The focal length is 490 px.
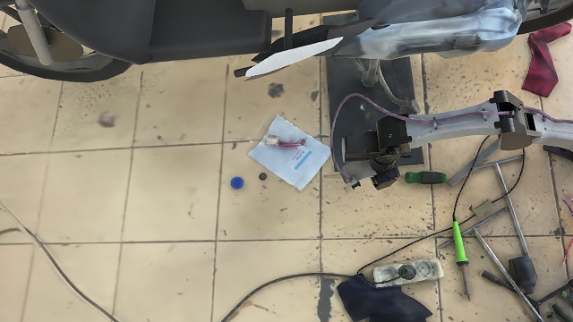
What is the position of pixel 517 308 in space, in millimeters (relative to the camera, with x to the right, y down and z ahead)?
(551, 351, 1166)

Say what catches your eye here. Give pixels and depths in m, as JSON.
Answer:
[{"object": "black cord", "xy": [479, 211], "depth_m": 1.242}, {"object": "parts bag", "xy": [277, 144], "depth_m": 1.388}, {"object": "maroon rag", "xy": [537, 43], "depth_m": 1.344}]

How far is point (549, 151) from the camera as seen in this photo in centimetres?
125.8

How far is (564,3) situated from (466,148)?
0.42 m

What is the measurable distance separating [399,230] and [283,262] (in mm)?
321

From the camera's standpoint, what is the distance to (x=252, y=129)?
1.46 m

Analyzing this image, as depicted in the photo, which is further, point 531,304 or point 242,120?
point 242,120

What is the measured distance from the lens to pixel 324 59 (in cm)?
148.5

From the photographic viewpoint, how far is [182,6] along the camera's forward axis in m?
1.27

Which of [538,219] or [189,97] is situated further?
[189,97]

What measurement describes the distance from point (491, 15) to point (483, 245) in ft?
1.81

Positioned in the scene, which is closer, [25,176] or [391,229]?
[391,229]

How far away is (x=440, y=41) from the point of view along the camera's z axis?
3.489ft

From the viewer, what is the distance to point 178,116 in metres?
1.53

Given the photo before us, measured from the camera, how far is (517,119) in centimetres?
100.6

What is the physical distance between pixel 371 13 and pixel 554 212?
673 mm

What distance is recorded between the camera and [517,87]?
133.2cm

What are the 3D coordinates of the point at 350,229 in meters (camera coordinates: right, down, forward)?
(0.171, 0.183, 1.309)
